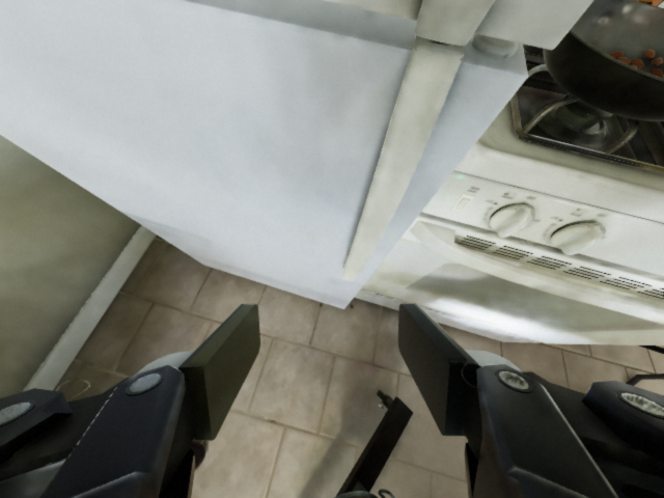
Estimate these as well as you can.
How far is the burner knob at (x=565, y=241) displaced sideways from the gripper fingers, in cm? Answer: 33.7 cm right, approximately.
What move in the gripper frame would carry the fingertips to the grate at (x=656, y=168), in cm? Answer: The gripper should go 39.7 cm right, 10.1 cm up and 17.9 cm forward.
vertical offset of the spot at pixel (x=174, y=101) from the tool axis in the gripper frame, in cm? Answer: For the arm to point straight at the spot at pixel (x=174, y=101), its up/down shift in the gripper frame is 15.1 cm up.
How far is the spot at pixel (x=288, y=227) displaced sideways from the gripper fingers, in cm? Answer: 7.6 cm left, approximately.
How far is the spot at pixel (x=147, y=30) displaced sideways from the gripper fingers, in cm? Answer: 13.1 cm left, approximately.
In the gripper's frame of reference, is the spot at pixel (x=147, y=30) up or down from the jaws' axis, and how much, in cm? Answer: For the arm to point straight at the spot at pixel (x=147, y=30), its up/down shift in the gripper frame is 17.6 cm up.
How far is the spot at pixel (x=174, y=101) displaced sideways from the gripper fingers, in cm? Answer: 14.8 cm left, approximately.
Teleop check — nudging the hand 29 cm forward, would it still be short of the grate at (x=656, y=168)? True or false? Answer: False.
